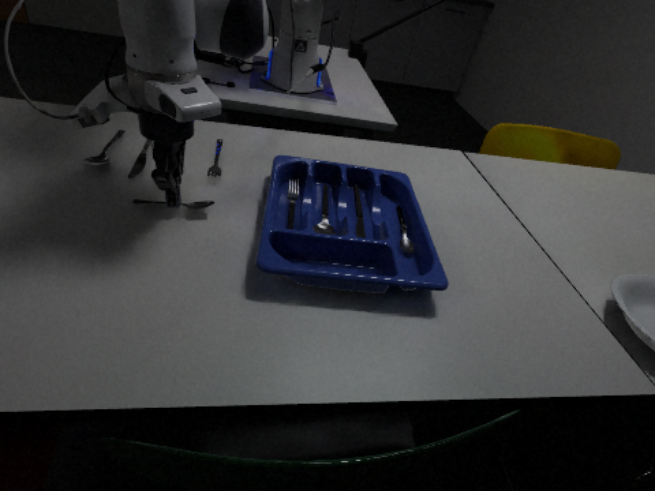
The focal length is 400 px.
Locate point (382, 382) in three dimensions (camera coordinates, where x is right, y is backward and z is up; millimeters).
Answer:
(68, -489, -169)

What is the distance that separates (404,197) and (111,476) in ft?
3.26

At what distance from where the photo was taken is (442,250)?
2.391ft

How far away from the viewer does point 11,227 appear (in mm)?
586

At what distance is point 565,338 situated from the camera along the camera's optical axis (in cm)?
60.3

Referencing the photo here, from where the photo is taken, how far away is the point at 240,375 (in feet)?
1.52

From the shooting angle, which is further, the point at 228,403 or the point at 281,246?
the point at 281,246

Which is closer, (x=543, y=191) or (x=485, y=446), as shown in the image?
(x=543, y=191)

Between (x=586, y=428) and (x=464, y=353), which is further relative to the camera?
(x=586, y=428)

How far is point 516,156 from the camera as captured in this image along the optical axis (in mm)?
1326

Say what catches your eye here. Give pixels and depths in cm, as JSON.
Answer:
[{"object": "blue tray", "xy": [360, 257], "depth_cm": 64.3}]

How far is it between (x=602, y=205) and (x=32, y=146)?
128.4cm

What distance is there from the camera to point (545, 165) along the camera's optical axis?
1.14 m

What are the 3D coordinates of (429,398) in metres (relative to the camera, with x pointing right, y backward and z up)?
(0.124, -0.482, -0.187)

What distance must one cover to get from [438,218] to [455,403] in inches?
16.24

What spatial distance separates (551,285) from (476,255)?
0.448 ft

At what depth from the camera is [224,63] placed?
127.3 cm

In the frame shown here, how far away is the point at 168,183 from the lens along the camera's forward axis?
0.59 meters
